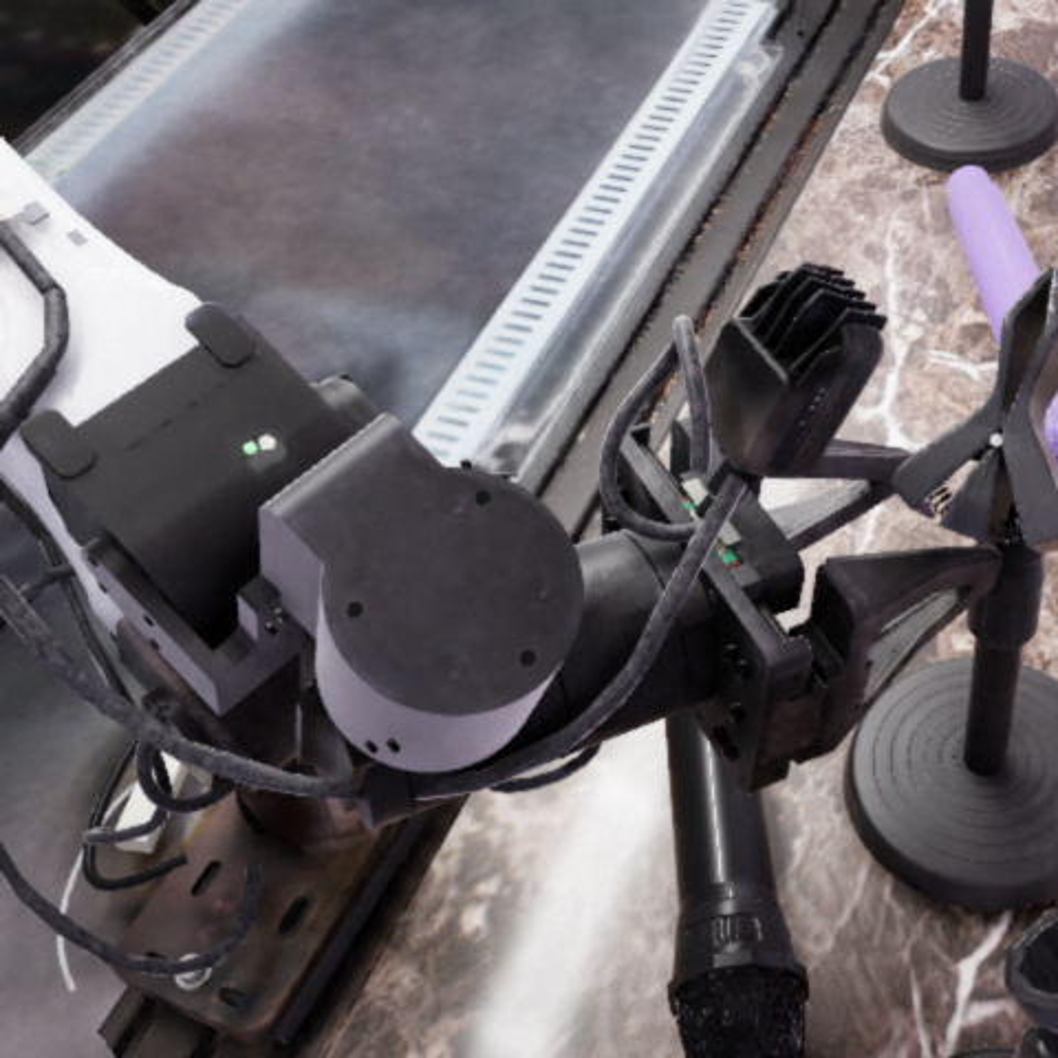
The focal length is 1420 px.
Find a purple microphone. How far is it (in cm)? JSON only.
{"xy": [981, 236], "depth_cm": 76.0}
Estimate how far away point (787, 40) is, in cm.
96.1
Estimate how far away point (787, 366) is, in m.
0.359
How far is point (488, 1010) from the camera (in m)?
0.534
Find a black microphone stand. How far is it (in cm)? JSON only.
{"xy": [1006, 821], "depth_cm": 54.8}
